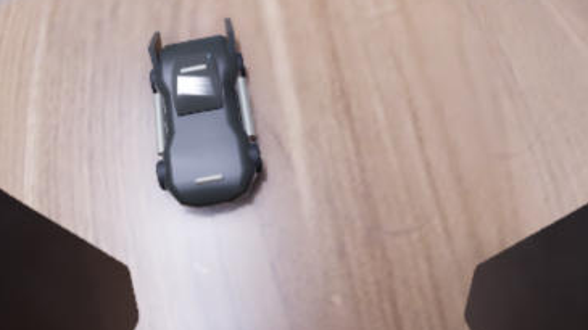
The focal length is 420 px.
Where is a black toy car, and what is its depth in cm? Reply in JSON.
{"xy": [207, 66], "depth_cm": 13.8}
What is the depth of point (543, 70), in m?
0.17
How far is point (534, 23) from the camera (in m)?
0.17
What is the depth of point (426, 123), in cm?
15.7
